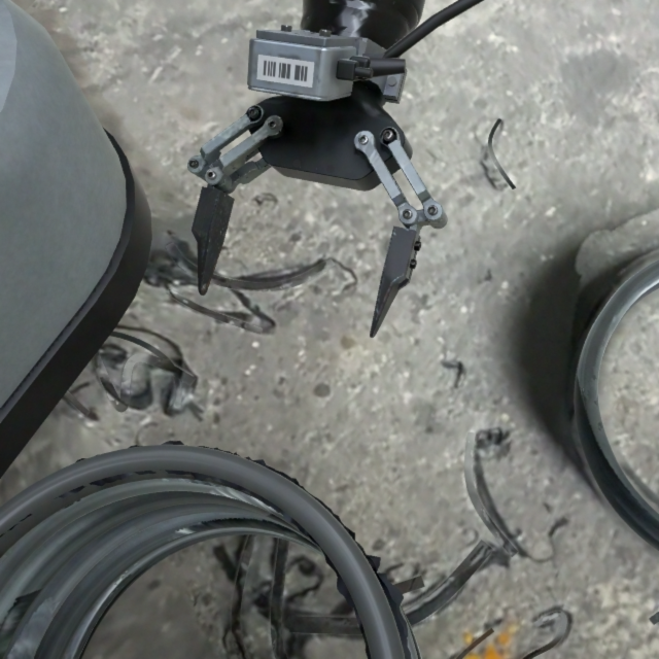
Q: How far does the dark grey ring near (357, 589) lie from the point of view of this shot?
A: Approximately 35 centimetres.
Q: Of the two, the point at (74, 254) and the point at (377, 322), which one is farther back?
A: The point at (74, 254) is farther.
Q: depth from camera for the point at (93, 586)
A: Estimated at 50 centimetres.
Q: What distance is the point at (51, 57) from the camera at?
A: About 51 centimetres.
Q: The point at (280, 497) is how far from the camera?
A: I'd say 37 centimetres.
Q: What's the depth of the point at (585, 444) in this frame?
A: It's roughly 54 centimetres from the lens.
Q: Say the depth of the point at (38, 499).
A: Roughly 39 centimetres from the viewpoint.
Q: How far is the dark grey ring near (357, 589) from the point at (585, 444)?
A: Around 26 centimetres.
